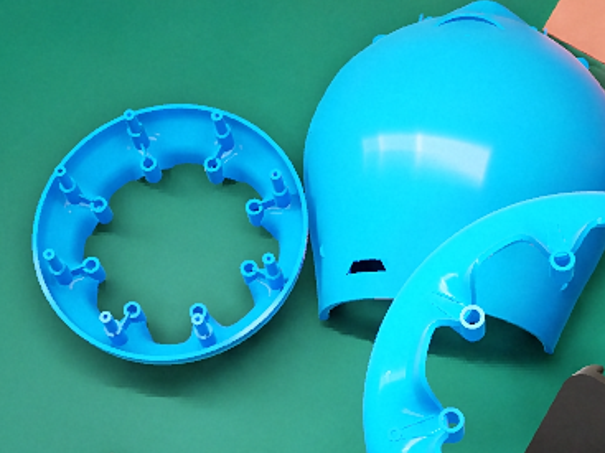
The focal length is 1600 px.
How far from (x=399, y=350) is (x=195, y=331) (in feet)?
0.455

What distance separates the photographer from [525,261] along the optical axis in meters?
0.607

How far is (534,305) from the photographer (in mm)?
610

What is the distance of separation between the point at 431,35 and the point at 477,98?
0.040m

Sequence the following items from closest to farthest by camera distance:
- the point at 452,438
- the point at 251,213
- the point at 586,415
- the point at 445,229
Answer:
the point at 586,415, the point at 452,438, the point at 445,229, the point at 251,213

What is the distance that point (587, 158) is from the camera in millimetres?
620

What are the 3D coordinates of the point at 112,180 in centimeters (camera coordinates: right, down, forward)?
(-8.0, -1.9, 67.4)

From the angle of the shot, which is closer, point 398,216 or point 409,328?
point 409,328

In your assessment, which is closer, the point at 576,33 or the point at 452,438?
the point at 452,438

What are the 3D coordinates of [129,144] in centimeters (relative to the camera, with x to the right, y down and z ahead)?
(-7.2, -3.4, 67.1)

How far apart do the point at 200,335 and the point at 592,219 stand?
0.582ft

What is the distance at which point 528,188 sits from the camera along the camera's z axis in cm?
60.8

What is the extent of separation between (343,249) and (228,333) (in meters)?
0.058

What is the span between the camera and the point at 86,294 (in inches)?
25.68

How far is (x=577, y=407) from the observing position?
396 mm

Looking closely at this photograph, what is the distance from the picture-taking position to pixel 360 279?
61.4cm

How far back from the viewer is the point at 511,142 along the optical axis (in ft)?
1.996
